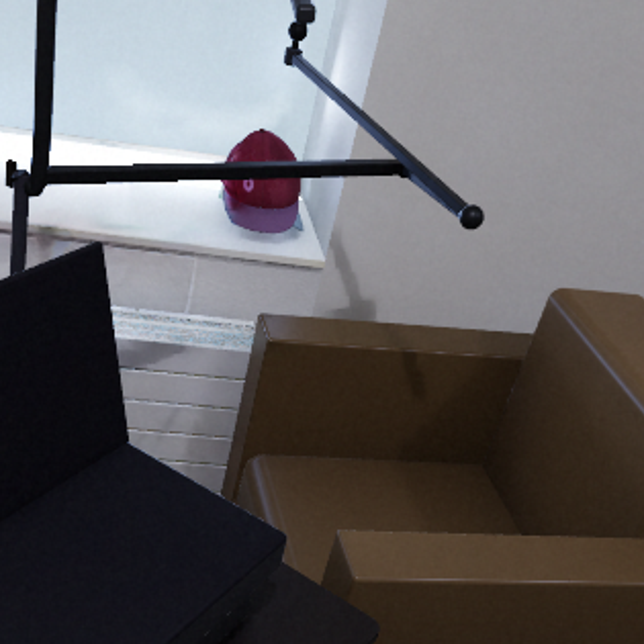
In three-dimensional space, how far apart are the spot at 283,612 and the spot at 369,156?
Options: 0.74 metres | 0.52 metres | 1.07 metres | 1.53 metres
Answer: 1.07 metres
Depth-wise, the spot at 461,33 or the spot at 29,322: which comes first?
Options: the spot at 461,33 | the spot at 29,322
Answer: the spot at 29,322
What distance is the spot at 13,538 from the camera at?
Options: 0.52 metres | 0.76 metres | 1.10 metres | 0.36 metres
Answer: 1.10 metres
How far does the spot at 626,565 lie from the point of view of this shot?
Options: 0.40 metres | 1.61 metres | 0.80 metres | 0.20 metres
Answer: 1.61 metres
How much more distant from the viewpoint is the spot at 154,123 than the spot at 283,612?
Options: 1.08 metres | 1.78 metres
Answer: 1.08 metres
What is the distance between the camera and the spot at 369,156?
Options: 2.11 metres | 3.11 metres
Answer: 2.11 metres
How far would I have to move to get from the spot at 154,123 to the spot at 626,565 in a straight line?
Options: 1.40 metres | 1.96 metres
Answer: 1.40 metres
